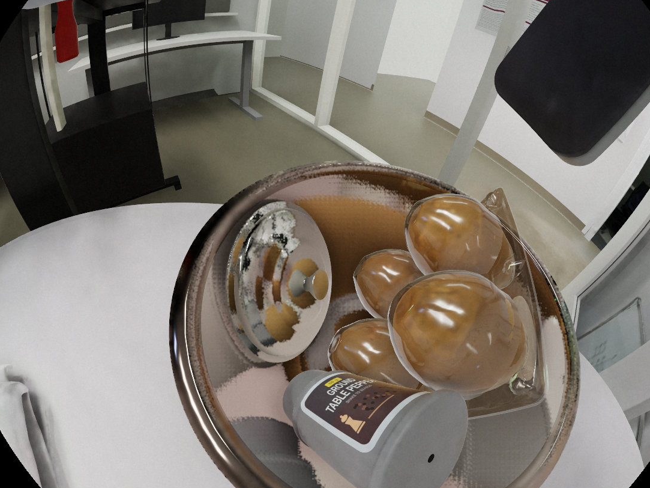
[request] depth check: the pepper shaker near (416, 438) vs the point at (355, 154), which is farther
[reply] point at (355, 154)
[request] From the viewpoint of this shot, is the small metal lid near (295, 277) under 0.2 metres away?
[reply] Yes.
[request] Does the camera see the point at (563, 293) at a greater distance than the point at (295, 320)?
[reply] Yes.
[request] Find the depth of the point at (177, 303). [m] Number only.
[reply] 0.081
[request] Distance of the point at (127, 350) relative to the point at (355, 154) (m)? Number only.
[reply] 1.852
[request] Which would the camera see as farther away: the point at (240, 165) or the point at (542, 411)?
[reply] point at (240, 165)
[request] Give the depth of the point at (127, 350) relative to the camera. [m] Number only.
[reply] 0.128
